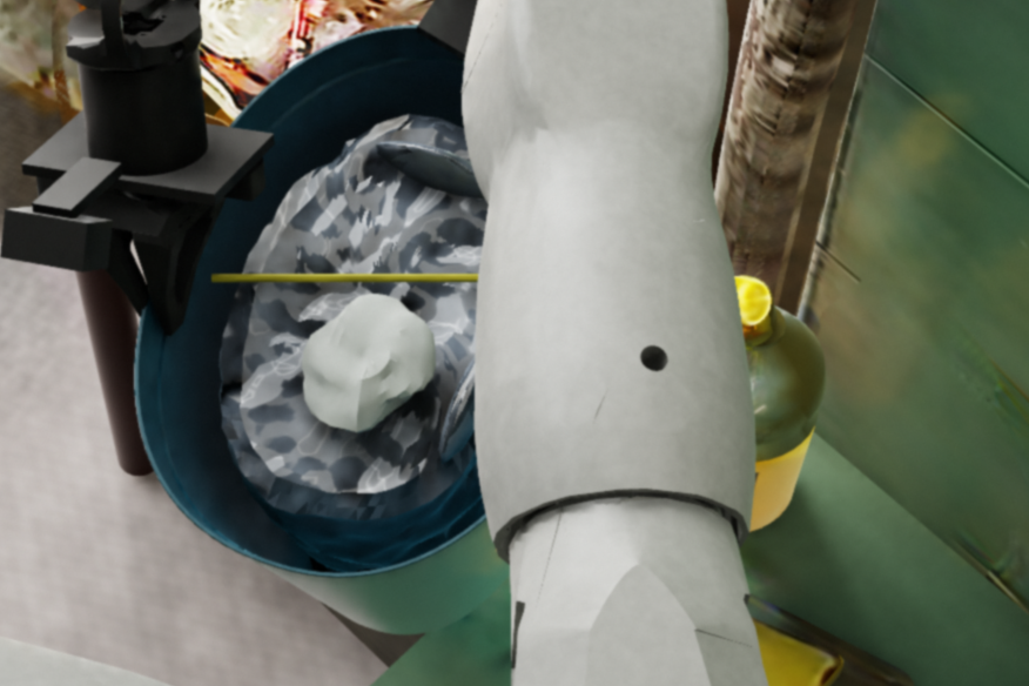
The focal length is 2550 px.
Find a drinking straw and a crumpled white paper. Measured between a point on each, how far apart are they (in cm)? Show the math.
Drinking straw: pixel (443, 278), depth: about 126.0 cm
Crumpled white paper: pixel (351, 391), depth: about 122.1 cm
Gap across the image: about 7.0 cm
Depth gap = 126.0 - 122.1 = 3.9 cm
Straight-line distance = sqrt(gap across the image^2 + depth gap^2) = sqrt(7.0^2 + 3.9^2) = 8.0 cm
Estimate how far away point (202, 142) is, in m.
1.211
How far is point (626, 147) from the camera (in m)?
0.975
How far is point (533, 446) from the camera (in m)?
0.924
